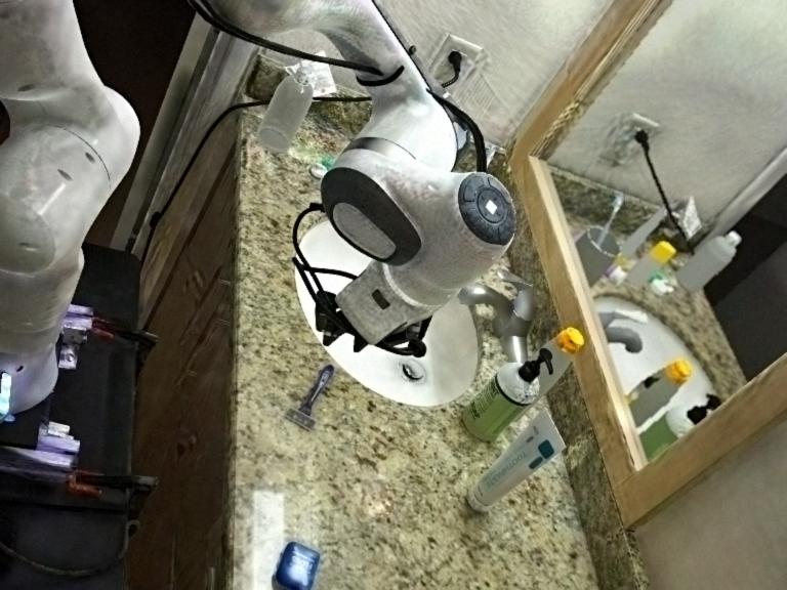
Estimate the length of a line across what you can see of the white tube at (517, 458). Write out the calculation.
Real size ≈ 5.2 cm
Edge pixels: (506, 448), (533, 473)
Size in pixels = √((533 - 506)² + (473 - 448)²) = 37 px
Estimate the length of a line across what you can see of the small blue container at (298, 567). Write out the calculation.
Real size ≈ 4.4 cm
Edge pixels: (279, 561), (315, 573)
Size in pixels = √((315 - 279)² + (573 - 561)²) = 38 px
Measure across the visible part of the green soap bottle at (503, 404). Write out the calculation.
Real size ≈ 6.8 cm
Edge pixels: (483, 386), (517, 417)
Size in pixels = √((517 - 483)² + (417 - 386)²) = 46 px
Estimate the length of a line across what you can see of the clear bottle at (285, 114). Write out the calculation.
Real size ≈ 6.3 cm
Edge pixels: (268, 106), (301, 122)
Size in pixels = √((301 - 268)² + (122 - 106)²) = 37 px
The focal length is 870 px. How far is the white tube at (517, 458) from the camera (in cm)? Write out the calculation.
Depth = focal length · real size / size in pixels = 870 · 5.2 / 37 = 122.3 cm
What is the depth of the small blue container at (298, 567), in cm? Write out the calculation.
Depth = focal length · real size / size in pixels = 870 · 4.4 / 38 = 100.7 cm
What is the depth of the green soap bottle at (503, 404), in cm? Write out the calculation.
Depth = focal length · real size / size in pixels = 870 · 6.8 / 46 = 128.6 cm
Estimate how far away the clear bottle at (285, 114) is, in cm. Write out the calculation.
Depth = focal length · real size / size in pixels = 870 · 6.3 / 37 = 148.1 cm
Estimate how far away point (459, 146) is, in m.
0.860
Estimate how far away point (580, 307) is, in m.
1.442
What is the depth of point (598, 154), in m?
1.536
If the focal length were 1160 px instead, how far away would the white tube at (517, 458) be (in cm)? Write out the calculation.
Depth = focal length · real size / size in pixels = 1160 · 5.2 / 37 = 163.0 cm
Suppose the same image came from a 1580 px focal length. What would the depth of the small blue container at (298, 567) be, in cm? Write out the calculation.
Depth = focal length · real size / size in pixels = 1580 · 4.4 / 38 = 182.9 cm
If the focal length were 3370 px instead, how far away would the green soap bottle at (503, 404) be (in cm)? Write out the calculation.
Depth = focal length · real size / size in pixels = 3370 · 6.8 / 46 = 498.2 cm
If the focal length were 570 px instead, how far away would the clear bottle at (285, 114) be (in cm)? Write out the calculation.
Depth = focal length · real size / size in pixels = 570 · 6.3 / 37 = 97.1 cm
